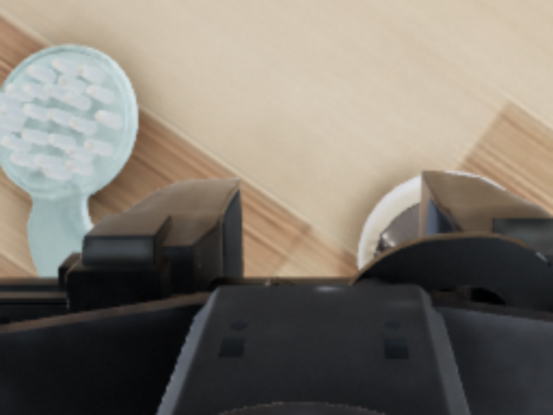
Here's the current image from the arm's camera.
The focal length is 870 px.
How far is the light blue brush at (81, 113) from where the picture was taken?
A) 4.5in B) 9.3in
B
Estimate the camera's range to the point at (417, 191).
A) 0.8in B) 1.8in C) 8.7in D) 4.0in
C
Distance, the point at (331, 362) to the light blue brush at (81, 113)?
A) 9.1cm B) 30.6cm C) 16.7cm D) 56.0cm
C
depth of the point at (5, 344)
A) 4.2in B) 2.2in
A
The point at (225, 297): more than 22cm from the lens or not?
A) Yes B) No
B
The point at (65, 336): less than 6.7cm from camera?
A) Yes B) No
B
